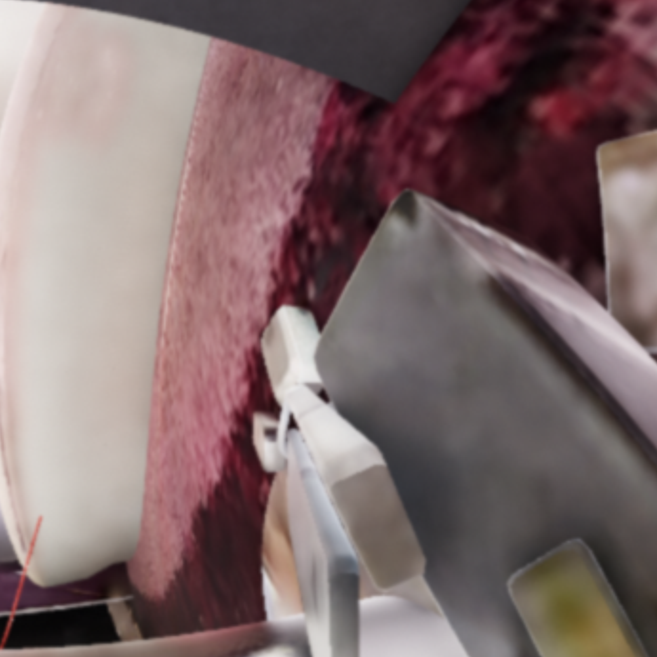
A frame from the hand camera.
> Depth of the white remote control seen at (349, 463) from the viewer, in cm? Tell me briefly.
Approximately 10.0 centimetres.
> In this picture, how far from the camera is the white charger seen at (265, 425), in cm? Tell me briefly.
Roughly 35.0 centimetres.
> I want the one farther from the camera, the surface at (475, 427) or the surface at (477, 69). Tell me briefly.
Farther: the surface at (477, 69)
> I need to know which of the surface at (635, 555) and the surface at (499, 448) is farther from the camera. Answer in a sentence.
The surface at (499, 448) sits farther back.
